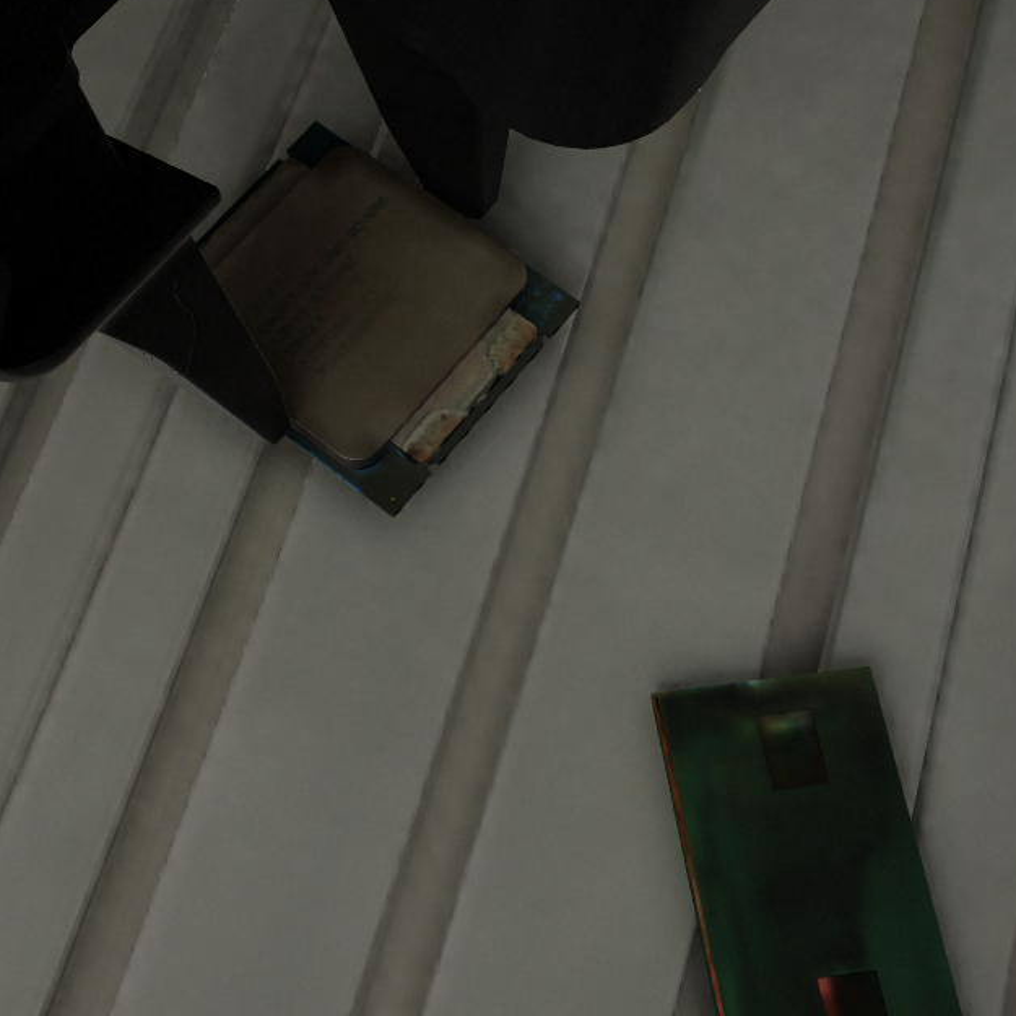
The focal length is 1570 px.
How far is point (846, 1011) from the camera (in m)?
0.203
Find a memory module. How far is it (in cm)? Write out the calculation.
Location: (841, 929)
Opposite edges: (687, 878), (913, 832)
Size in pixels = √((913 − 687)² + (878 − 832)²) = 231 px
Physical size ≈ 3.1 cm
Depth = focal length × physical size ÷ size in pixels = 1570 × 3.1 ÷ 231 = 21.1 cm
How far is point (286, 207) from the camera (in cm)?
24.3
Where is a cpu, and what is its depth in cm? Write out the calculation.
Location: (389, 366)
Opposite edges: (239, 199), (484, 414)
Size in pixels = √((484 − 239)² + (414 − 199)²) = 326 px
Physical size ≈ 5.2 cm
Depth = focal length × physical size ÷ size in pixels = 1570 × 5.2 ÷ 326 = 25.0 cm
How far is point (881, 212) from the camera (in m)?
0.258
